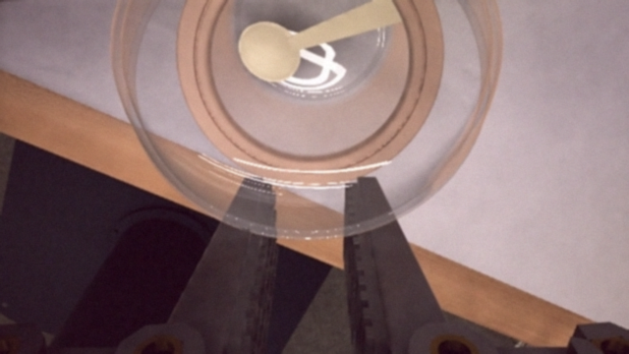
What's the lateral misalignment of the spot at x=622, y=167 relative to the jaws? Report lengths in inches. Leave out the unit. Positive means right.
6.7
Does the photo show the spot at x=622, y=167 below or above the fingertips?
above
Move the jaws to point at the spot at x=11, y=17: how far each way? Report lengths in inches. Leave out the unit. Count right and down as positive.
(-5.6, -1.4)
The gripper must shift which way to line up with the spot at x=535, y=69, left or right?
right
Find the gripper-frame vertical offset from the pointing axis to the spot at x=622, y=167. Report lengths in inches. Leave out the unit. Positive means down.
1.7
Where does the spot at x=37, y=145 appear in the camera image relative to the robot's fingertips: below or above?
above
